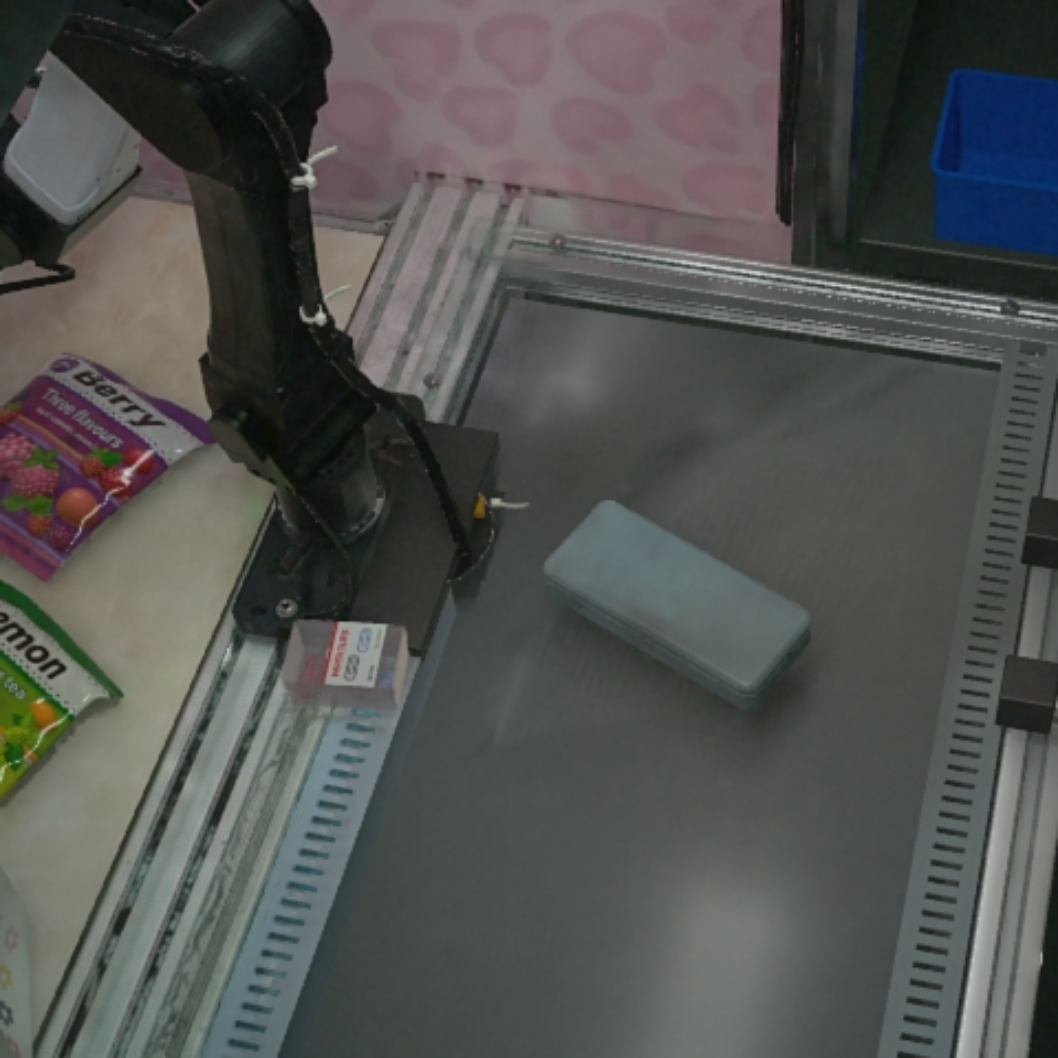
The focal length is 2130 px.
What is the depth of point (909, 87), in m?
1.677
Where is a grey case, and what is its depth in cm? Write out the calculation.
Position in the image: (629, 594)
Edge pixels: (566, 538), (788, 667)
Apparent size = sqrt((788 - 566)^2 + (667 - 538)^2) = 257 px
True size: about 16.6 cm
Distance from the camera = focal length * true size / apparent size = 2130 * 16.6 / 257 = 137.6 cm
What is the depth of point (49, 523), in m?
1.379
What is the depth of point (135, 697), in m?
1.320
